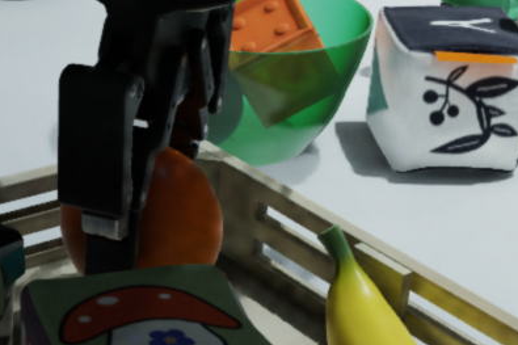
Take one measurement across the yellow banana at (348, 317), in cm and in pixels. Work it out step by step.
Actual size ≈ 2.9 cm
Opposite edges: (326, 332), (382, 295)
Apparent size = sqrt((382 - 326)^2 + (332 - 295)^2) = 67 px
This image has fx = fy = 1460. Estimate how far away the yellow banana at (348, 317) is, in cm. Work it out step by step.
Distance from the camera = focal length * actual size / apparent size = 1460 * 2.9 / 67 = 63.2 cm
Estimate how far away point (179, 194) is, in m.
0.609
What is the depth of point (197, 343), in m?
0.499
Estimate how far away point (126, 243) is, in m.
0.603
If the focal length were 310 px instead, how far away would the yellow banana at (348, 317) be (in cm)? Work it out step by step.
Distance from the camera = focal length * actual size / apparent size = 310 * 2.9 / 67 = 13.4 cm
